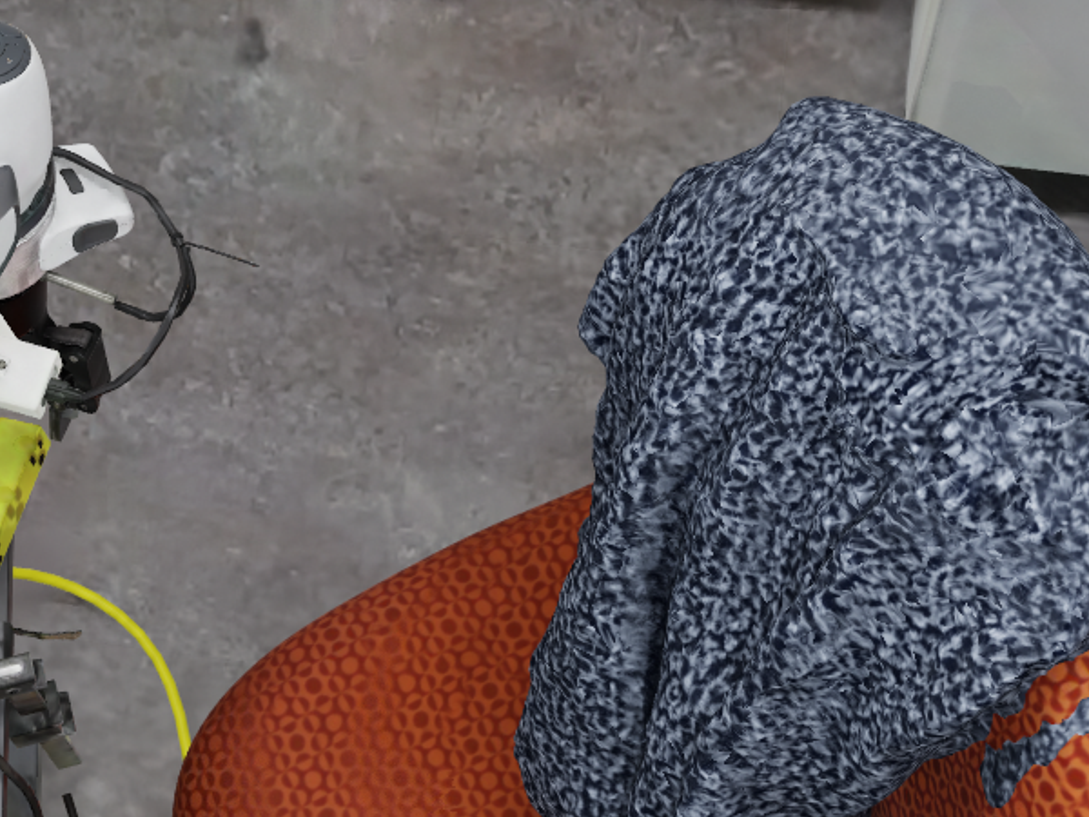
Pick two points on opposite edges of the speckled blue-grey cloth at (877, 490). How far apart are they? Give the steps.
Physical span ≈ 42.5 cm
Endpoints: (877, 109), (877, 802)
Span in the image = 802 − 109 = 693 px
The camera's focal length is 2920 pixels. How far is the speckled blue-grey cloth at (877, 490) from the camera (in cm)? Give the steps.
Distance from the camera = focal length × physical span / span in the image = 2920 × 42.5 / 693 = 179.1 cm
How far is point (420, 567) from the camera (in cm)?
219.7
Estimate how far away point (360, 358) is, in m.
2.80
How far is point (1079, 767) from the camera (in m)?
1.69
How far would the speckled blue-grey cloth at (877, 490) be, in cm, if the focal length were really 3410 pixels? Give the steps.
Distance from the camera = focal length × physical span / span in the image = 3410 × 42.5 / 693 = 209.1 cm
